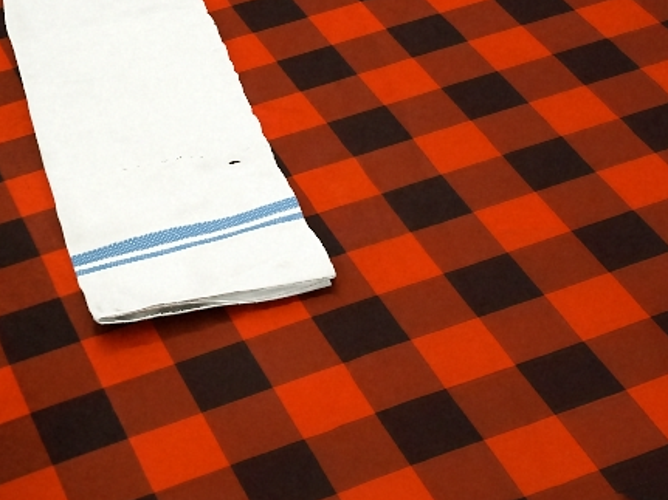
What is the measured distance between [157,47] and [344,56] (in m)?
0.130

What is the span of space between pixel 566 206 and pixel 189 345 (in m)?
0.239

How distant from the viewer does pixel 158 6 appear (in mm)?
1138

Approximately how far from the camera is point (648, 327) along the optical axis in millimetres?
865

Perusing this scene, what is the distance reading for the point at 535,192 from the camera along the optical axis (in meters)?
0.957

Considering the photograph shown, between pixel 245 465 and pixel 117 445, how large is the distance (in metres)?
0.070

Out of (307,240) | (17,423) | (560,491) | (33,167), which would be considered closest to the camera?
(560,491)

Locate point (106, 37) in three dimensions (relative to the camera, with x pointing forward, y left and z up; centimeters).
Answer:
(111.0, 15.9, 14.8)

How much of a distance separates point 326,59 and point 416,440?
0.349m

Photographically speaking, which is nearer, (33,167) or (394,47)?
(33,167)

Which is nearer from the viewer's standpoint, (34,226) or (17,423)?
(17,423)

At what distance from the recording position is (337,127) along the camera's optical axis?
3.343 feet

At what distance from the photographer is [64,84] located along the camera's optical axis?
1.063m

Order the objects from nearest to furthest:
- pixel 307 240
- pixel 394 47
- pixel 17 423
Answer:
pixel 17 423 → pixel 307 240 → pixel 394 47

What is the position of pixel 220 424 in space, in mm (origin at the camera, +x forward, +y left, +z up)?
(831, 59, -91)

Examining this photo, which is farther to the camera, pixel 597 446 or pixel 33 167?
pixel 33 167

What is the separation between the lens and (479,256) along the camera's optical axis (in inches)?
36.12

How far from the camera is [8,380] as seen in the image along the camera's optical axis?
2.841 ft

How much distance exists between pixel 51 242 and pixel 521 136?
0.296 meters

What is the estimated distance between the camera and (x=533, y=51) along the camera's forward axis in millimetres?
1068

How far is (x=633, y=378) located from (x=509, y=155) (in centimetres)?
19.9

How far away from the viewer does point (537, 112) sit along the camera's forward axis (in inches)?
40.05

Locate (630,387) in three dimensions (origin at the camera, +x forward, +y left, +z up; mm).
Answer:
(833, -152, -71)
